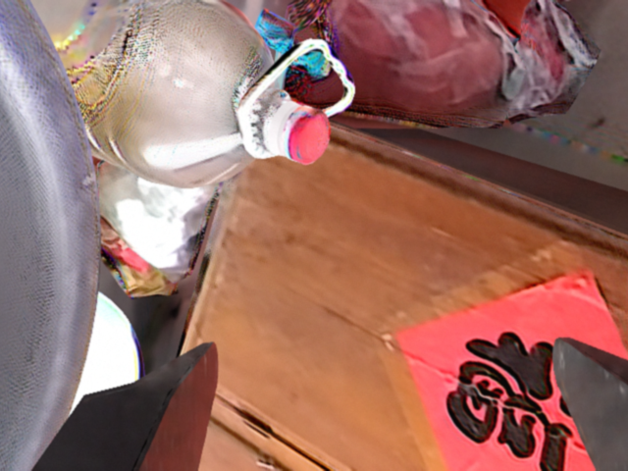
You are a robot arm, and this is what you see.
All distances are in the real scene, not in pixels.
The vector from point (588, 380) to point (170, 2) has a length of 538 mm.
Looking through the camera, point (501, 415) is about 630 mm away.
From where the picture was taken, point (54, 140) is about 267 mm away.
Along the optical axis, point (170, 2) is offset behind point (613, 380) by 484 mm.
